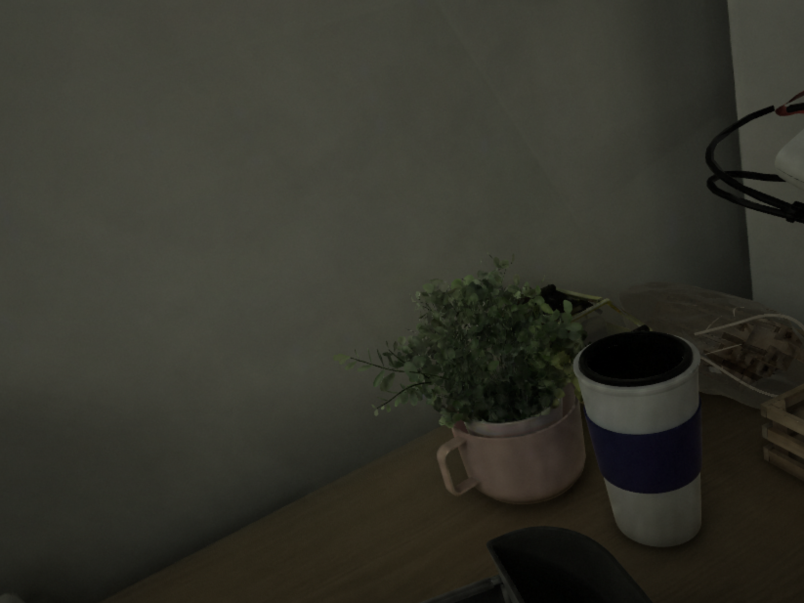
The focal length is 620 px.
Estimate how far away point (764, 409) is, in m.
0.542
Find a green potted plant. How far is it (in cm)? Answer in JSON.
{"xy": [528, 342], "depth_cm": 59.0}
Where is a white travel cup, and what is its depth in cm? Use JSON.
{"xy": [619, 369], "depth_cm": 52.4}
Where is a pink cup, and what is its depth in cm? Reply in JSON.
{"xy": [544, 455], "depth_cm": 56.3}
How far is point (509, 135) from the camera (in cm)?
75.4
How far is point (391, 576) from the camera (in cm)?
56.9
